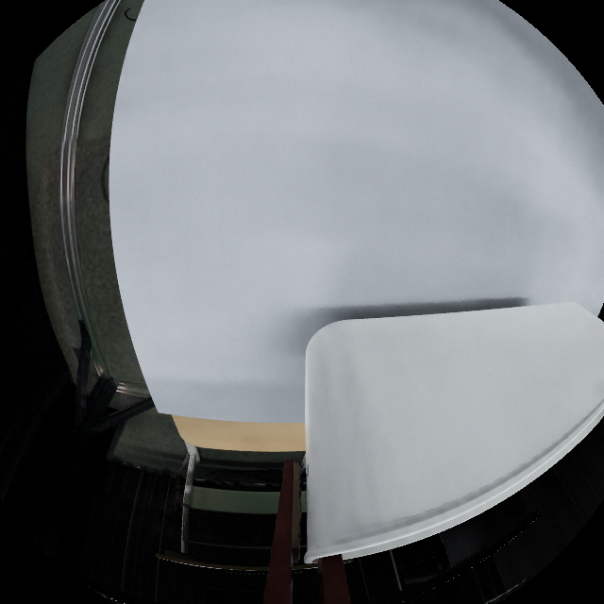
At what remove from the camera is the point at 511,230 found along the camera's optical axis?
15.3 centimetres

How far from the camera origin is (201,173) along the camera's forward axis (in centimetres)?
11.8

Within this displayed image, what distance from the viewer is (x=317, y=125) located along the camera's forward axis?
113mm

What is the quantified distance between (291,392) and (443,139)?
22.5cm

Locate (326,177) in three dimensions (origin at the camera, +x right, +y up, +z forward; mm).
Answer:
(14, 70, 128)

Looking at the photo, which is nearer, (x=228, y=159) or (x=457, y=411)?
(x=457, y=411)

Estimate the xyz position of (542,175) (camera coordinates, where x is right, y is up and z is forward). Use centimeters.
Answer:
(22.0, 11.6, 12.9)

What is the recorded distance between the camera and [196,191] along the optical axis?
0.12m

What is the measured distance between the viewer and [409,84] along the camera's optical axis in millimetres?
100

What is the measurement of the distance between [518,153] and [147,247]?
0.29 metres

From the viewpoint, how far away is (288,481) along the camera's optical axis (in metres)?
0.08

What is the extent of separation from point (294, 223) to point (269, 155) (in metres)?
0.04

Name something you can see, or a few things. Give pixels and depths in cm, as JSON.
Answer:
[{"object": "long white bin", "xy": [390, 480], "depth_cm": 4.5}]

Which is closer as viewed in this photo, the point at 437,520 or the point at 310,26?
the point at 437,520

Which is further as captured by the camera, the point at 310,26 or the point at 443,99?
the point at 443,99

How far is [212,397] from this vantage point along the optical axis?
0.20m

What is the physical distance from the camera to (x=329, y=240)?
145mm

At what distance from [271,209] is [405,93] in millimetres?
113
